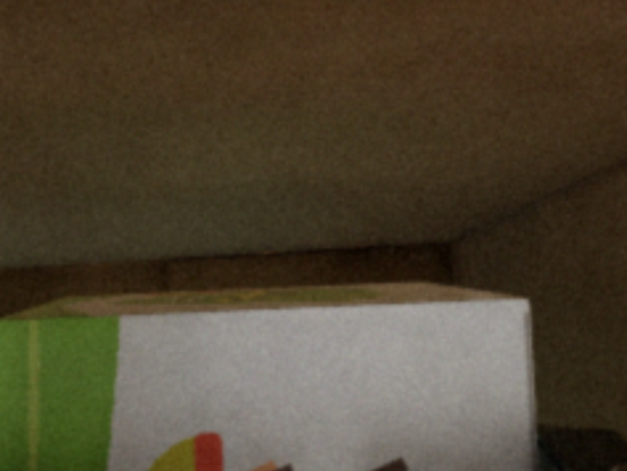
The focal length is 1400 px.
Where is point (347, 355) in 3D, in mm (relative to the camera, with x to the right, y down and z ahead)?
(5, 16, 187)

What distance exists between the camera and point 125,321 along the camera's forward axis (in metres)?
0.185

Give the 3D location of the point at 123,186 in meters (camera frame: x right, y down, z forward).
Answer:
(-0.039, -0.010, 0.281)

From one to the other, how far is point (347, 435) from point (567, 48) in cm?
5.8

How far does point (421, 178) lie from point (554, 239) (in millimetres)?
62

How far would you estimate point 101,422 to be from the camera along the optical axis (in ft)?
0.604

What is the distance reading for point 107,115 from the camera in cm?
20.2

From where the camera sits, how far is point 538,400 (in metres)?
0.373

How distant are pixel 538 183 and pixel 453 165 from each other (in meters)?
0.047

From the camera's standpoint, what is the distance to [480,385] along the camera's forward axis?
0.617 feet

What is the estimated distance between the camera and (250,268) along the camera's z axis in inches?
18.51

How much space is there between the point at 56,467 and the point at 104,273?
0.289 metres

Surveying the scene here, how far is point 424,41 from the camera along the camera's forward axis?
0.165 m

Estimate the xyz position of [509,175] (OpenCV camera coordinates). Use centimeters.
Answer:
(4.2, -1.3, 30.1)

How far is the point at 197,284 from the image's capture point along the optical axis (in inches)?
18.44

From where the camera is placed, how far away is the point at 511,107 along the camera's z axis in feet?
0.702
